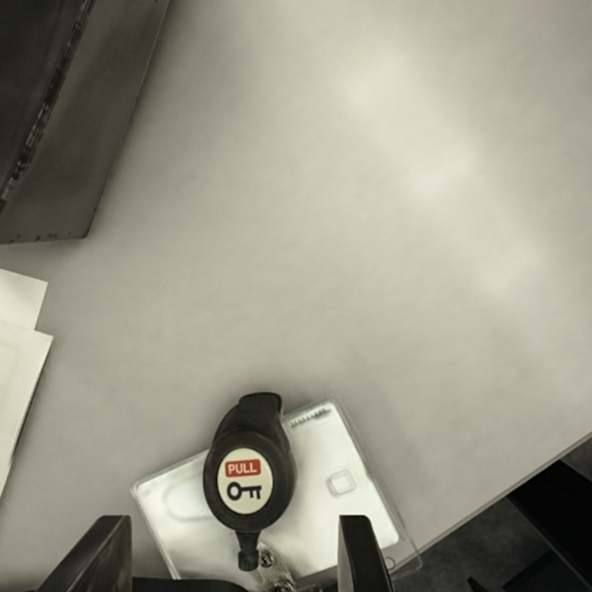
<question>i need the depth for the point at x=374, y=340
I need it in cm.</question>
<answer>~14.8 cm</answer>
<question>i need the depth for the point at x=568, y=354
I need it in cm.</question>
<answer>~14.8 cm</answer>
<question>i need the depth for the point at x=478, y=589
I need it in cm.</question>
<answer>~32.9 cm</answer>
<question>i need the depth for the point at x=538, y=388
I need it in cm.</question>
<answer>~14.9 cm</answer>
<question>i need the depth for the point at x=378, y=348
I need it in cm.</question>
<answer>~14.8 cm</answer>
